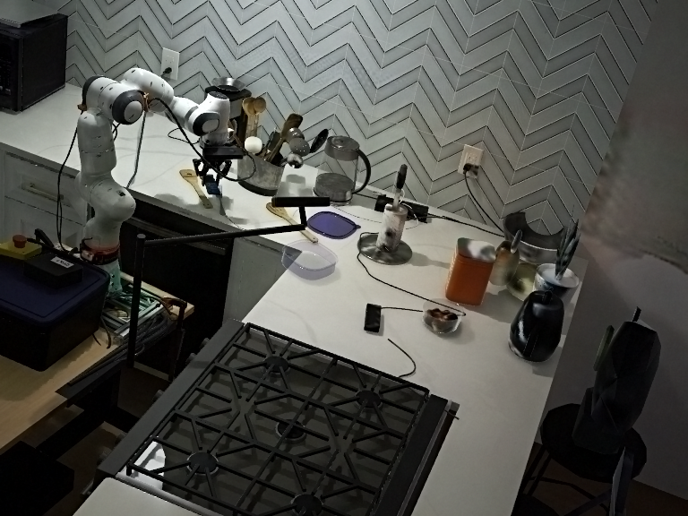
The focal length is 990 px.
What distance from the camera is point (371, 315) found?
10.447ft

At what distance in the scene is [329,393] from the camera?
9.393ft

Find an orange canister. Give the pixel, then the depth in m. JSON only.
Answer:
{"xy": [469, 259], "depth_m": 3.297}

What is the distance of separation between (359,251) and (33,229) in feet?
4.425

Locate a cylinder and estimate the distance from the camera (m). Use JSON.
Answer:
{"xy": [395, 219], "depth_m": 3.488}

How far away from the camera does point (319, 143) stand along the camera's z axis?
3715 mm

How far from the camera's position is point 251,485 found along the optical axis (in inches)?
96.59

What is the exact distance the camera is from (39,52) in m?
4.001

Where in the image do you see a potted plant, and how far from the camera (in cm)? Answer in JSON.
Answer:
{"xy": [557, 279], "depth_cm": 331.6}

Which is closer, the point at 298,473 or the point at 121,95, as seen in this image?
the point at 298,473

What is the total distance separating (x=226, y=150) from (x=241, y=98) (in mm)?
527

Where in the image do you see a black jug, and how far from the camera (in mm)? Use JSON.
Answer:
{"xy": [537, 312], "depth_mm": 3096}

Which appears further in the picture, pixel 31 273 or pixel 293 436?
pixel 31 273

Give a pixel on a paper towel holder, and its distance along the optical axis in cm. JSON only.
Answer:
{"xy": [401, 259], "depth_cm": 355.3}

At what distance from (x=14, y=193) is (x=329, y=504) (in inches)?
81.53

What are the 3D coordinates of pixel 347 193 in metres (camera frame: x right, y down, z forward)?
(0.012, -0.250, 3.815)

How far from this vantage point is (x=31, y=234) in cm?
395.6

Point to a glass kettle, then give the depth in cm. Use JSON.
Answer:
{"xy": [341, 160], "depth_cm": 373.6}

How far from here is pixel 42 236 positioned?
3496 millimetres

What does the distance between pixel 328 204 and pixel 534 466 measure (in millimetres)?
1358

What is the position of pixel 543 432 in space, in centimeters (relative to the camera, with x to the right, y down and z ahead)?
(66.2, 57.9, 329.8)

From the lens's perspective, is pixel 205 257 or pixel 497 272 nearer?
pixel 497 272

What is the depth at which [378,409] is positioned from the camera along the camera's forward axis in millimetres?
2786
